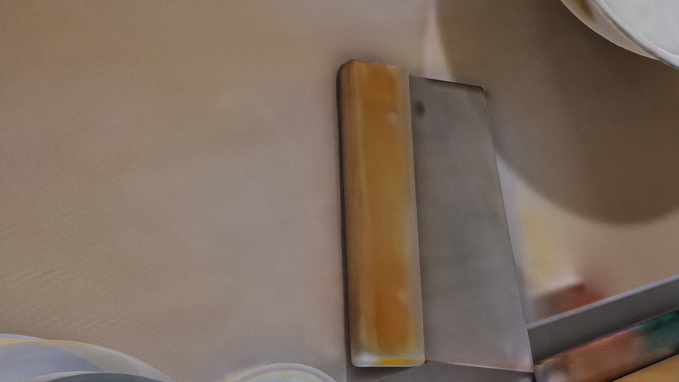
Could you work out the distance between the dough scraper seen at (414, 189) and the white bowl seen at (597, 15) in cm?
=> 13.2cm.
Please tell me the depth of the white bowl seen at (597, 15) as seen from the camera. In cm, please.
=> 57.9cm.
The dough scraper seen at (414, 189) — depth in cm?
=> 55.7cm.
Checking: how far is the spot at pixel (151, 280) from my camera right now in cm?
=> 49.2cm.
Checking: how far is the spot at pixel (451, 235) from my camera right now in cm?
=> 57.2cm.
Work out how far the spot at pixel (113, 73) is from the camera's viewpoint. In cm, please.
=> 50.2cm.
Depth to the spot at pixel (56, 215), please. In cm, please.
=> 47.6cm.
